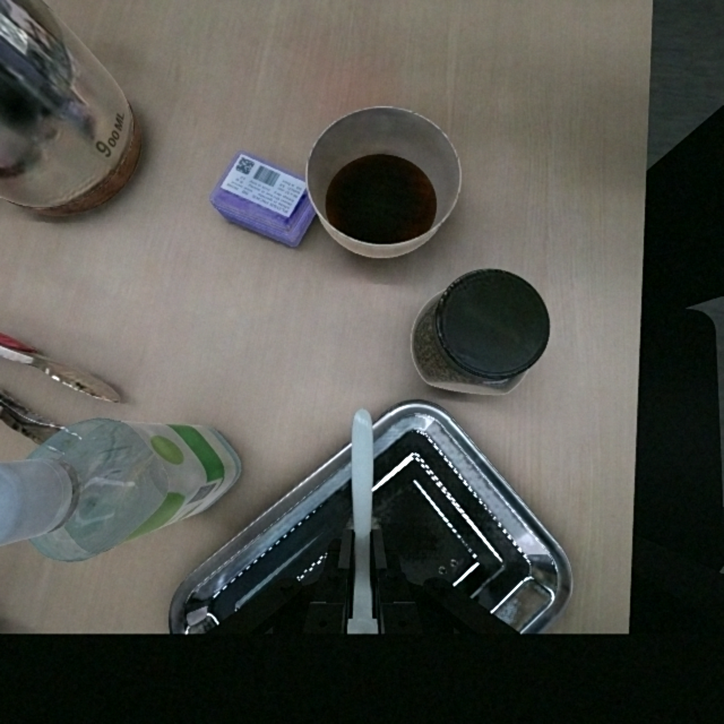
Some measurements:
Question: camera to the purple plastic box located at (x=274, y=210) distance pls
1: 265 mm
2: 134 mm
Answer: 1

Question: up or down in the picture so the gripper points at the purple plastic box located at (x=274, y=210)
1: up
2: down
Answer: 1

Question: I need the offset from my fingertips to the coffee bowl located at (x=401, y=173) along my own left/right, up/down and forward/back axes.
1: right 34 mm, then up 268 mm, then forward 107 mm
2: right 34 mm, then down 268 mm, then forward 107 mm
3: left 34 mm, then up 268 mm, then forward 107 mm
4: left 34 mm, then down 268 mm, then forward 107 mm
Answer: 1

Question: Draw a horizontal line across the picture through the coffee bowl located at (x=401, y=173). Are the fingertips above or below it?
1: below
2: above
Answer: 1

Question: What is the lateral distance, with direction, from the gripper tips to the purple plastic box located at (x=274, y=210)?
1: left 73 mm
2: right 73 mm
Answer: 1

